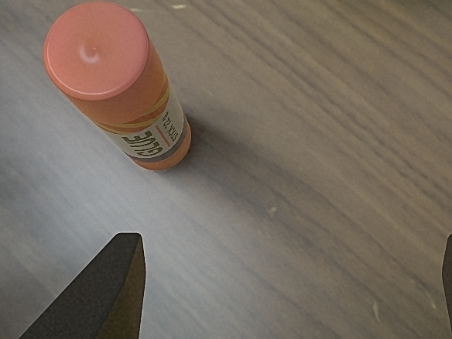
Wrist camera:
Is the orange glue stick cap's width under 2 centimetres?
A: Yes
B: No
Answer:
B
